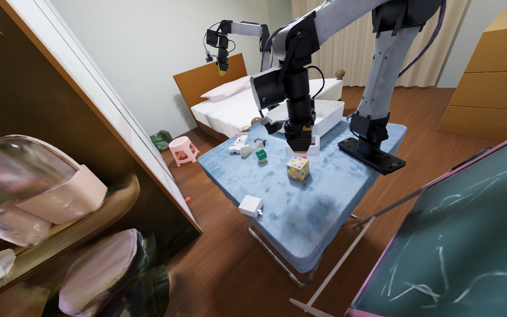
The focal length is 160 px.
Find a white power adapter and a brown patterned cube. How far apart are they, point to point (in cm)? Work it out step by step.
White power adapter: pixel (249, 202), depth ~ 48.1 cm
Brown patterned cube: pixel (294, 168), depth ~ 51.8 cm
Offset in the image plane ~ 17.9 cm
Depth offset = 51.8 - 48.1 = 3.7 cm
Distance = sqrt(offset in the image plane**2 + depth offset**2) = sqrt(17.9**2 + 3.7**2) = 18.3 cm
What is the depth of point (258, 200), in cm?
47.9
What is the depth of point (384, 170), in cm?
46.2
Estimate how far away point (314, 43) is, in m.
0.292
